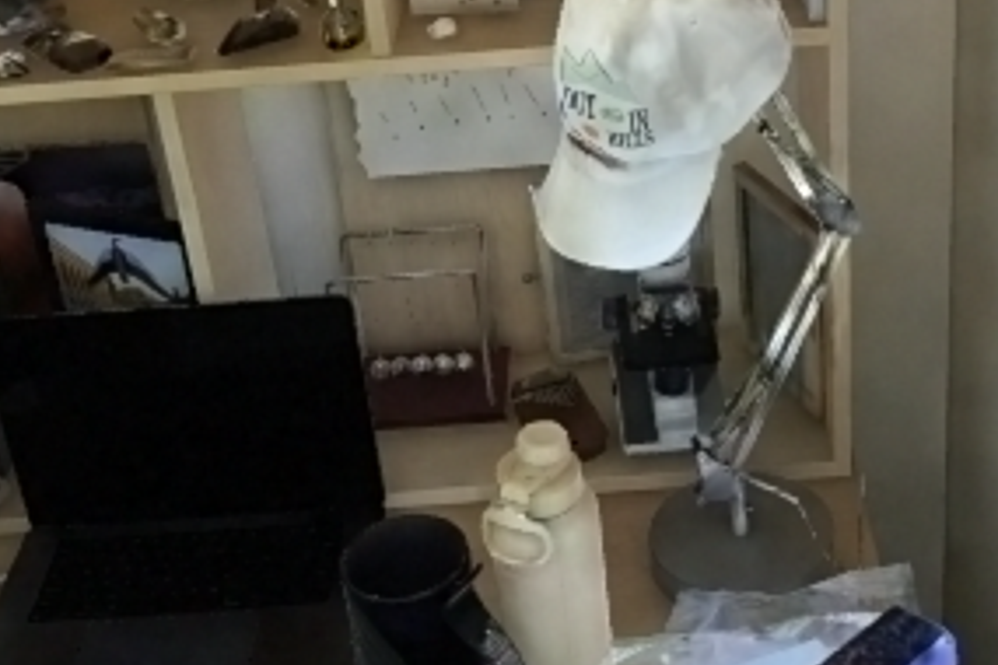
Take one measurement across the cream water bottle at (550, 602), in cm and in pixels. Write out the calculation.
Actual size ≈ 8.8 cm
Endpoints: (497, 608), (605, 597)
Apparent size = √((605 − 497)² + (608 − 597)²) = 109 px
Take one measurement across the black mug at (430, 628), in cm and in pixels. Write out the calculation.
Actual size ≈ 11.6 cm
Endpoints: (356, 661), (486, 605)
Apparent size = √((486 − 356)² + (661 − 605)²) = 142 px
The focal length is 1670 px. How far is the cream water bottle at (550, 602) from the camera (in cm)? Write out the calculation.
Depth = focal length × actual size / apparent size = 1670 × 8.8 / 109 = 134.8 cm
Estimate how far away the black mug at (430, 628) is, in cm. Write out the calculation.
Depth = focal length × actual size / apparent size = 1670 × 11.6 / 142 = 136.4 cm
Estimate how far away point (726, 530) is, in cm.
154.6
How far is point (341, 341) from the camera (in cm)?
157.0
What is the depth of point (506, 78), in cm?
170.4
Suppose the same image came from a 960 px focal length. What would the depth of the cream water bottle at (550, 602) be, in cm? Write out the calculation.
Depth = focal length × actual size / apparent size = 960 × 8.8 / 109 = 77.5 cm
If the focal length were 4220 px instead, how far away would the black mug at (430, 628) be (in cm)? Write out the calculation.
Depth = focal length × actual size / apparent size = 4220 × 11.6 / 142 = 344.7 cm
